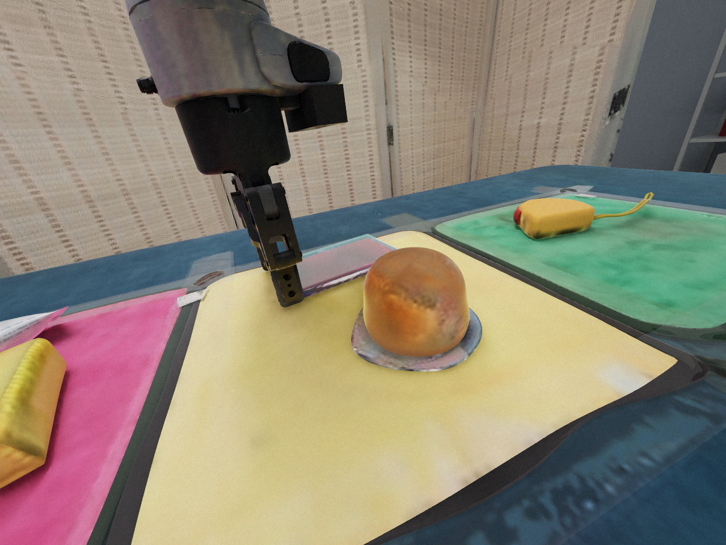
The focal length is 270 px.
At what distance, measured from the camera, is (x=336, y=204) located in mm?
835

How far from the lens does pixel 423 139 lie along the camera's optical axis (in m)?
0.866

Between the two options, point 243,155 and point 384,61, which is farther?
point 384,61

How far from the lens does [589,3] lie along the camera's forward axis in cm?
62.0

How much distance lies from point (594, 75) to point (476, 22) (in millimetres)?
463

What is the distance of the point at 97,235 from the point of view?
594 mm

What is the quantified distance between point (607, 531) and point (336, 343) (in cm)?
15.0

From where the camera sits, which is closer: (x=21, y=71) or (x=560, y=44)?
(x=21, y=71)

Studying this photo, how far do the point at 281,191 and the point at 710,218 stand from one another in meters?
0.460

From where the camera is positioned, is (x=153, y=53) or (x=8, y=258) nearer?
(x=153, y=53)

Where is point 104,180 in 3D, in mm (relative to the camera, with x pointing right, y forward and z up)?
(-558, 592, 197)

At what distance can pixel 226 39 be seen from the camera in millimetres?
167

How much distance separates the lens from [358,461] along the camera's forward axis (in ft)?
0.406

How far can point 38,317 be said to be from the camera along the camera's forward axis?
0.742 ft

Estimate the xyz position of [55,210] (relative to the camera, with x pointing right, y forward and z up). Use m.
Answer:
(-0.600, 0.536, 0.120)

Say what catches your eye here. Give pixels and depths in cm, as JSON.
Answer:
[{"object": "yellow tape measure", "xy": [546, 218], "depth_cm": 29.9}]

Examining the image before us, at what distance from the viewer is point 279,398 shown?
0.159 meters

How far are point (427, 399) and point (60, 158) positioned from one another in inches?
30.95
